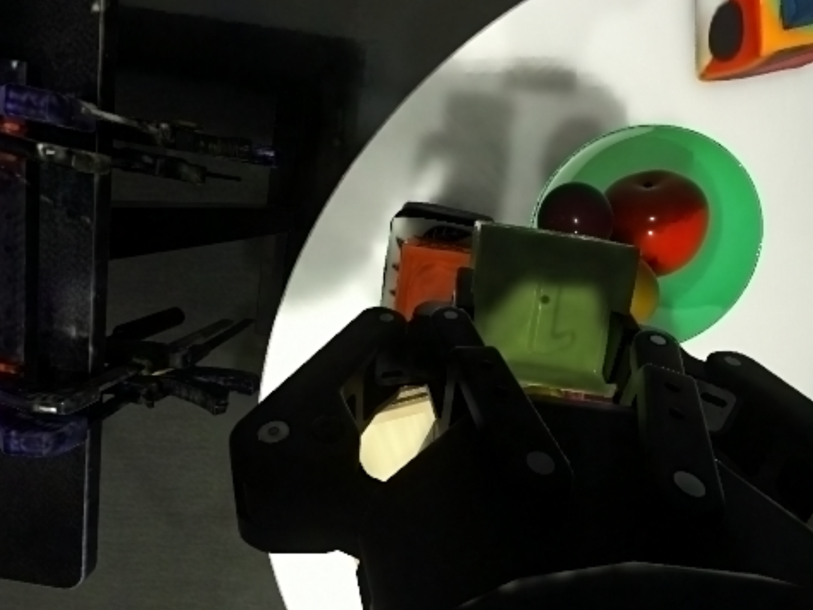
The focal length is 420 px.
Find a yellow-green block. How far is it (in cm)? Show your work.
Position in the image: (551, 317)
Edge pixels: (534, 385), (559, 231)
Apparent size = sqrt((559 - 534)^2 + (385 - 231)^2) = 156 px
Physical size ≈ 5.4 cm
Distance = focal length * physical size / apparent size = 420 * 5.4 / 156 = 14.5 cm
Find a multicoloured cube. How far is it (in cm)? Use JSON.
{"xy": [728, 26], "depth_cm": 29.5}
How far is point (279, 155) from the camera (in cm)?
40.0
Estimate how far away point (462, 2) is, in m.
1.017
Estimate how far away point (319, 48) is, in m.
1.050
